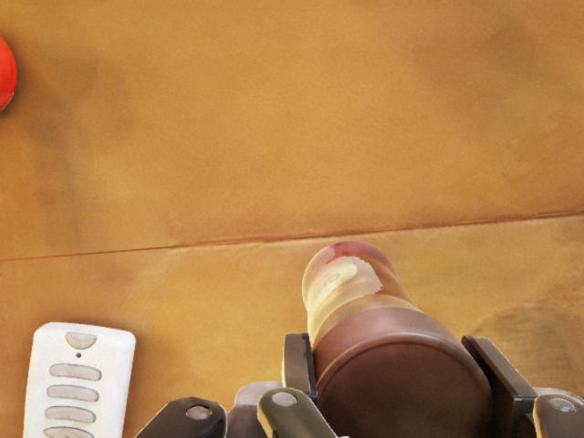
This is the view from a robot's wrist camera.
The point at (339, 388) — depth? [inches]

5.4 in

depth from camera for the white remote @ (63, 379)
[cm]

27.3 cm

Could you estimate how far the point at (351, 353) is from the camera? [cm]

13.4 cm

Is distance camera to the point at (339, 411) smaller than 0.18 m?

yes

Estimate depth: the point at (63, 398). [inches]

10.7 in

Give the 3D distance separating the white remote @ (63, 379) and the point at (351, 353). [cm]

19.7 cm

